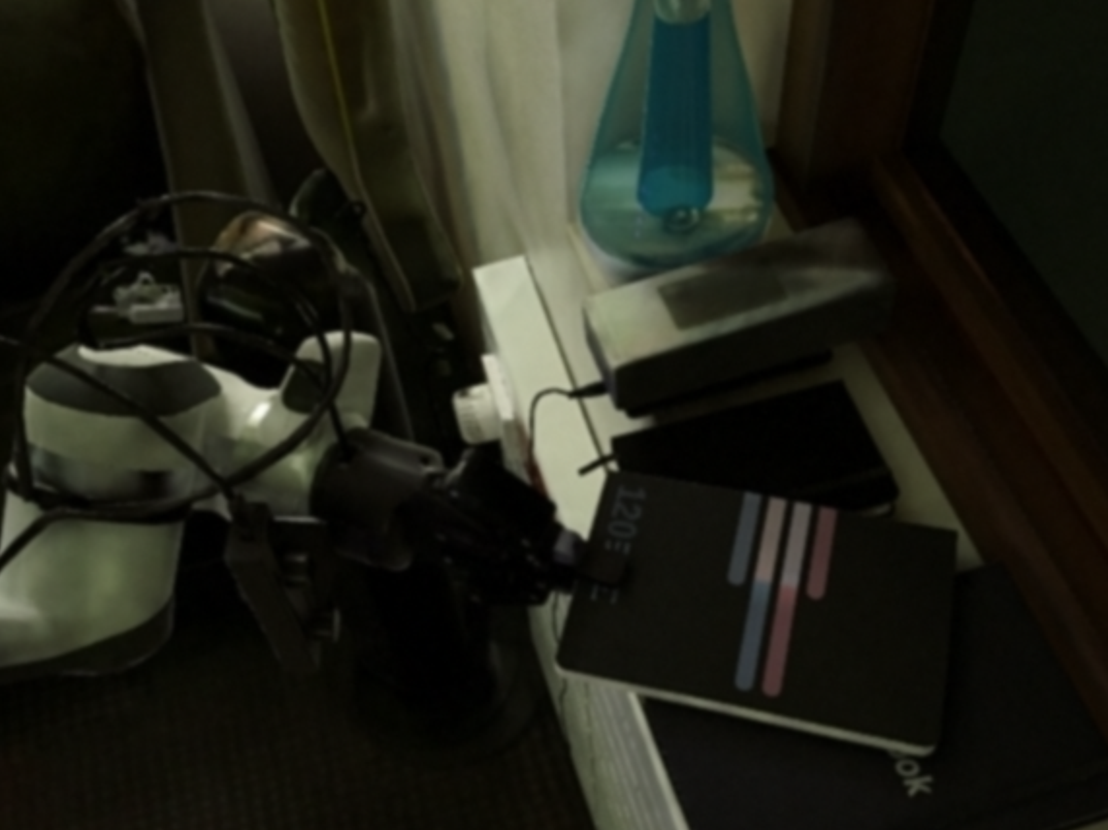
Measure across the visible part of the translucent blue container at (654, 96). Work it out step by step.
Physical size: about 15.1 cm
Opposite edges: (634, 1), (690, 265)
Apparent size = sqrt((690 - 634)^2 + (265 - 1)^2) = 270 px
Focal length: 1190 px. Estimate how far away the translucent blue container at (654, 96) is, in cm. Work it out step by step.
Distance = focal length * physical size / apparent size = 1190 * 15.1 / 270 = 66.6 cm
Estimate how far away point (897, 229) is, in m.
0.78
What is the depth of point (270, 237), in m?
1.12
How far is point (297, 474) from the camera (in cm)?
66.5
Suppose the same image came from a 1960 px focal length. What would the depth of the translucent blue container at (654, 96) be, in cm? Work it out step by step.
Distance = focal length * physical size / apparent size = 1960 * 15.1 / 270 = 109.6 cm
